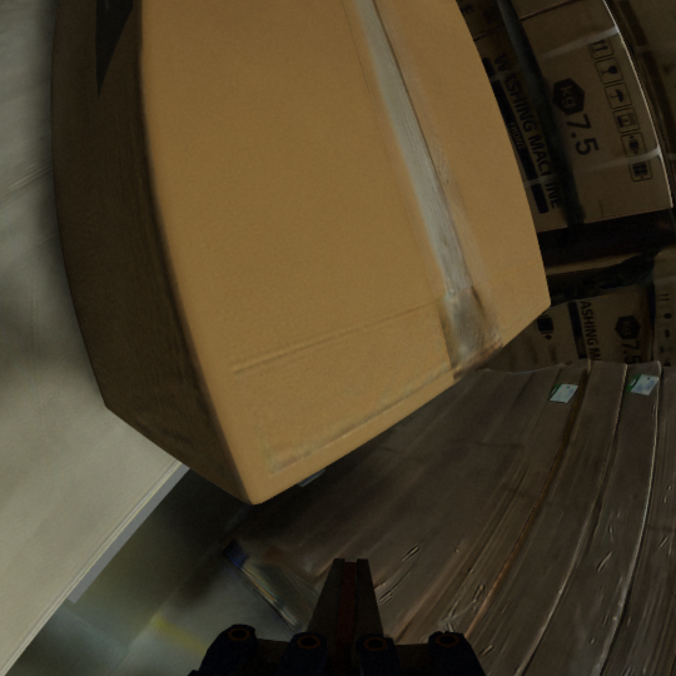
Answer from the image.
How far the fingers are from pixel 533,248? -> 10.5 in.
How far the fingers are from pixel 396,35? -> 11.4 in.
